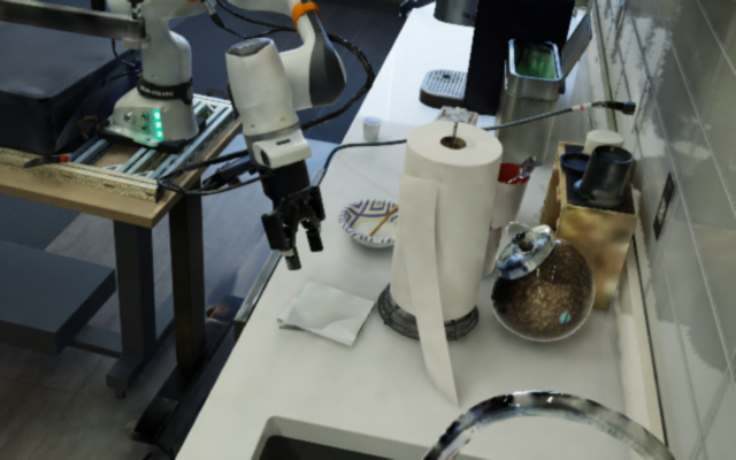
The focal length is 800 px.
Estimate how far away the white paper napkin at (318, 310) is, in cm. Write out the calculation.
True size ≈ 13.2 cm
Edges: (289, 303), (365, 321)
Apparent size = √((365 - 289)² + (321 - 303)²) = 78 px
Depth = focal length · true size / apparent size = 800 · 13.2 / 78 = 135.4 cm
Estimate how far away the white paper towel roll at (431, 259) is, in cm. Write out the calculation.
True size ≈ 14.4 cm
Edges: (393, 253), (482, 269)
Apparent size = √((482 - 393)² + (269 - 253)²) = 90 px
Depth = focal length · true size / apparent size = 800 · 14.4 / 90 = 128.0 cm
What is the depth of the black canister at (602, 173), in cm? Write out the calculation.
True size ≈ 10.7 cm
Edges: (597, 205), (608, 145)
Apparent size = √((608 - 597)² + (205 - 145)²) = 61 px
Depth = focal length · true size / apparent size = 800 · 10.7 / 61 = 140.3 cm
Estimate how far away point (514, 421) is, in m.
1.168
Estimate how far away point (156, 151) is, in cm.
189.8
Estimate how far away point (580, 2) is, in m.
2.438
